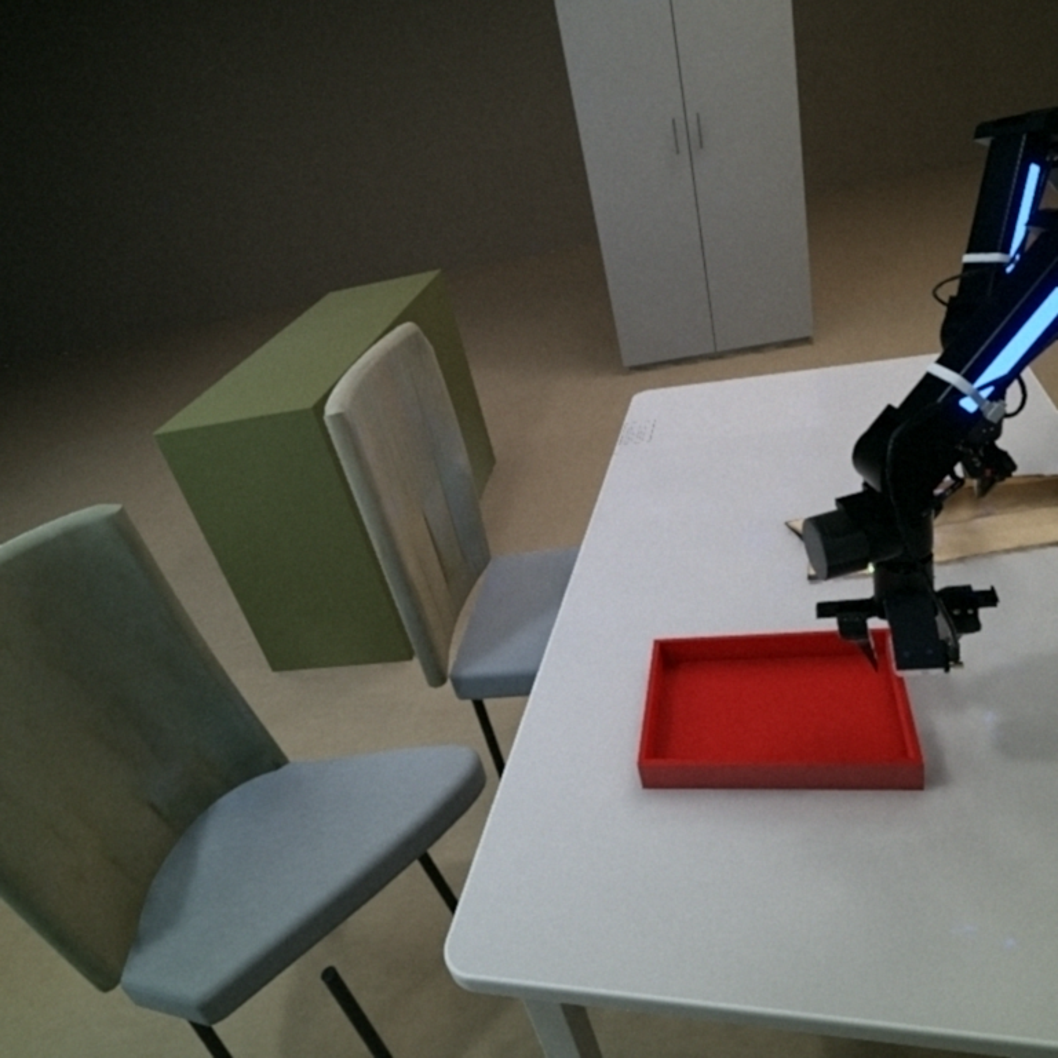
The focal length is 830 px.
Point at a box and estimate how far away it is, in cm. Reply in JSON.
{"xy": [788, 715], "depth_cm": 96.4}
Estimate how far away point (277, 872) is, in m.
1.309
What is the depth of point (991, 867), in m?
0.757
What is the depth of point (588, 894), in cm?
83.1
